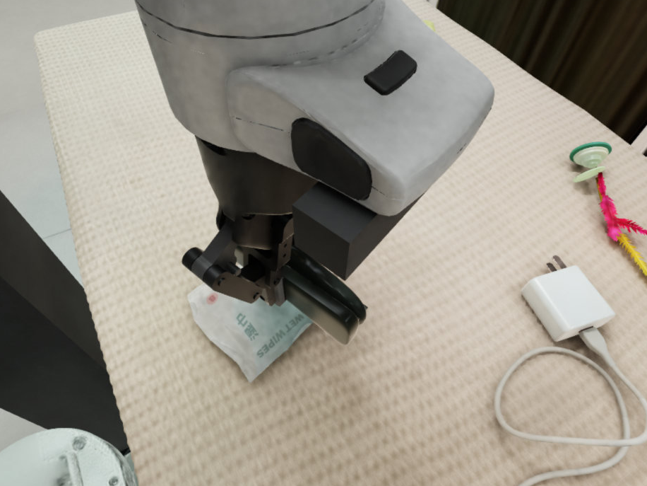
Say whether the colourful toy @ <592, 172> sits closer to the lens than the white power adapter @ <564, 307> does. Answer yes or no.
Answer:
no
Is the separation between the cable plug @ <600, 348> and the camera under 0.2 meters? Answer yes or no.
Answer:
no
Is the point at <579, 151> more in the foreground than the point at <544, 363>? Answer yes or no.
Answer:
no
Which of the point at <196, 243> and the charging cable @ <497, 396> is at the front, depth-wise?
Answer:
charging cable @ <497, 396>
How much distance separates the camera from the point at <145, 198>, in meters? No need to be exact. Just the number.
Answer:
0.45
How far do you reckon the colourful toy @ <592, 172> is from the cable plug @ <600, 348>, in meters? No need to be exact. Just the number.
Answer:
0.21
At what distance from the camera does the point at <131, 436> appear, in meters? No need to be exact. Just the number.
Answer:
0.32
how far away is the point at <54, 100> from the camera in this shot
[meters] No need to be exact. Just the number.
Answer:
0.54
